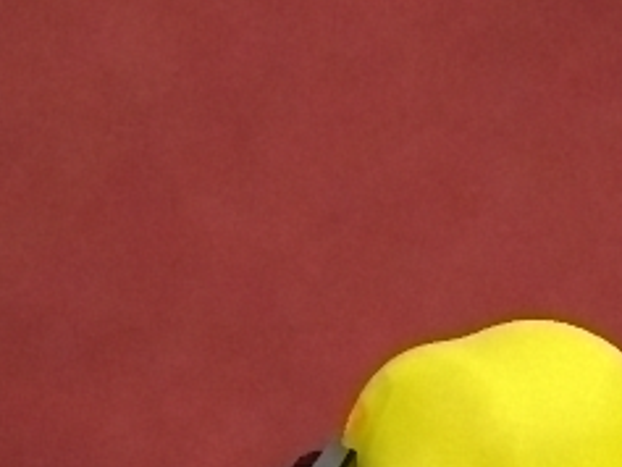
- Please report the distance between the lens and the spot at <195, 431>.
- From the viewpoint of this photo, the spot at <195, 431> is 0.318 m away.
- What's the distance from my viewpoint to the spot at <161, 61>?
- The camera is separated from the spot at <161, 61> by 0.315 m.
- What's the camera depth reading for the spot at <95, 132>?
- The depth of the spot at <95, 132> is 0.321 m.
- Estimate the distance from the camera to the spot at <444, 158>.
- In this image, the depth of the spot at <444, 158> is roughly 0.296 m.
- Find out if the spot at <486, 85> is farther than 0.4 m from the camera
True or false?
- False
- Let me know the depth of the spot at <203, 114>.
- In camera coordinates, the spot at <203, 114> has a depth of 0.313 m.
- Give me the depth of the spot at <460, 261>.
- Relative to the camera, the spot at <460, 261> sits at a depth of 0.296 m.
